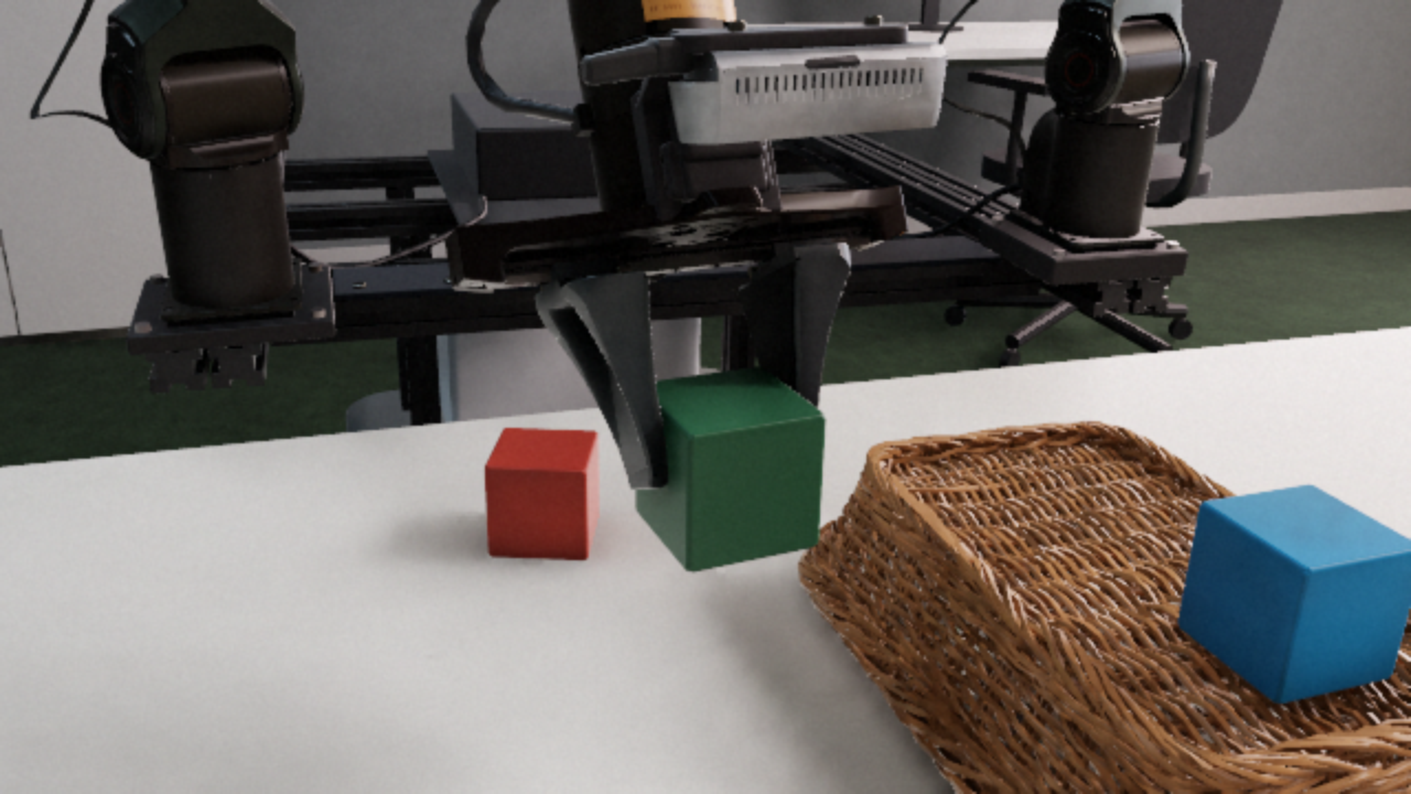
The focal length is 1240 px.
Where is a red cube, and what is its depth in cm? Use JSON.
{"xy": [554, 481], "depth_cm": 59.4}
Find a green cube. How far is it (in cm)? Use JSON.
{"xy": [766, 453], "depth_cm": 40.1}
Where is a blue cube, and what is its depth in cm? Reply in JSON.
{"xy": [1312, 559], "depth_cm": 38.4}
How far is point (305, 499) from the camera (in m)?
0.666
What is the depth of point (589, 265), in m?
0.407
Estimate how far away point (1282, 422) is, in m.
0.797
